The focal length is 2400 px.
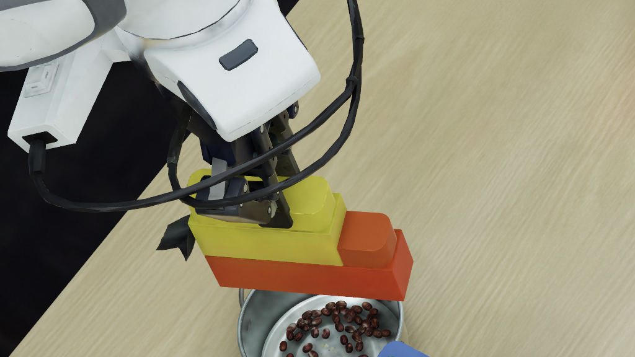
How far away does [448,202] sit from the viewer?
1.805 m

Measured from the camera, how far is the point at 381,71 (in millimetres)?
1886

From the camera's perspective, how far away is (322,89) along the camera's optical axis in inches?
74.35

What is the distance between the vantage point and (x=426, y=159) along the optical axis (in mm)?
1831

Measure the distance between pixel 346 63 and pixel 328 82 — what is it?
0.072ft

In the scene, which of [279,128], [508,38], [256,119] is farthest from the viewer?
[508,38]

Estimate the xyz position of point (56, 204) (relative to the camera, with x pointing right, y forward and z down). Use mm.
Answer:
(-142, 1307, 14)

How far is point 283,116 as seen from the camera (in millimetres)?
1436

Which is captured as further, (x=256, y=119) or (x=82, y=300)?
(x=82, y=300)

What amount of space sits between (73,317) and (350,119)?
22.49 inches

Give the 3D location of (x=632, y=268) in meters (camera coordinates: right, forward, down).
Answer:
(0.228, 1.740, 0.065)

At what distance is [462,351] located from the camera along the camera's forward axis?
5.680ft

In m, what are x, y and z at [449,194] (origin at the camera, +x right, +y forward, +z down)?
(0.099, 1.809, 0.012)

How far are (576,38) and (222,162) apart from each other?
551 mm

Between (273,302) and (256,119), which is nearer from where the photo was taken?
(256,119)

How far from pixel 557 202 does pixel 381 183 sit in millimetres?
137

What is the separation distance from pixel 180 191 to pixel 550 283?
1.723 feet

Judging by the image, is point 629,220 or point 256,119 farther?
point 629,220

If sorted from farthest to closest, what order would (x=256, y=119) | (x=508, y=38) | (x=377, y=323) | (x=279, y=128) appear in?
1. (x=508, y=38)
2. (x=377, y=323)
3. (x=279, y=128)
4. (x=256, y=119)

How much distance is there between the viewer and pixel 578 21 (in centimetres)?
187.4

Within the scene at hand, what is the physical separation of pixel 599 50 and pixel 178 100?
1.917 ft

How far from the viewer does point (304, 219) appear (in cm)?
147.6

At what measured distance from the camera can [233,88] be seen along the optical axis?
4.212ft
